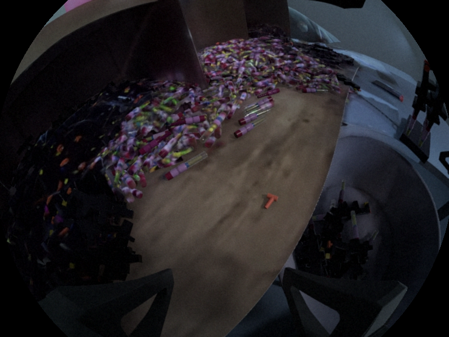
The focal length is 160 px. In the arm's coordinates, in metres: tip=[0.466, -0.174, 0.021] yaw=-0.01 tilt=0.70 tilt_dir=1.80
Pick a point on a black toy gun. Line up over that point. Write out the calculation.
Black toy gun: pixel (110, 260)
Where the gripper would land: (236, 278)
Offset right in the image ≈ -0.131 m
Offset up in the image ≈ 0.001 m
Image right, in the arm's axes = (cos(yaw), sin(yaw)) = (cos(-0.01), sin(-0.01)) = (1.000, -0.010)
Image up, in the arm's axes = (-sin(yaw), cos(yaw)) = (0.010, 1.000)
Move = offset right · image right + offset up · image up = -0.131 · (1.000, -0.010) + 0.001 · (0.010, 1.000) = (-0.131, 0.002) m
Goal = tip + move = (0.466, -0.174) + (-0.131, 0.002) = (0.335, -0.172) m
Length of the move = √((-0.131)² + 0.002²) = 0.131 m
Lined up before the move (within 0.02 m)? 0.131 ≥ 0.02, so no
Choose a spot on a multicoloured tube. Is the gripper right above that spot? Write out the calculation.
Multicoloured tube: pixel (117, 177)
Where the gripper would land: (236, 278)
Offset right in the image ≈ -0.159 m
Offset up in the image ≈ 0.111 m
Image right, in the arm's axes = (cos(yaw), sin(yaw)) = (cos(-0.01), sin(-0.01)) = (1.000, -0.010)
Image up, in the arm's axes = (-sin(yaw), cos(yaw)) = (0.010, 1.000)
Move = offset right · image right + offset up · image up = -0.159 · (1.000, -0.010) + 0.111 · (0.010, 1.000) = (-0.158, 0.113) m
Goal = tip + move = (0.466, -0.174) + (-0.158, 0.113) = (0.308, -0.061) m
Length of the move = √((-0.158)² + 0.113²) = 0.194 m
Lined up (within 0.02 m)? 0.194 ≥ 0.02, so no
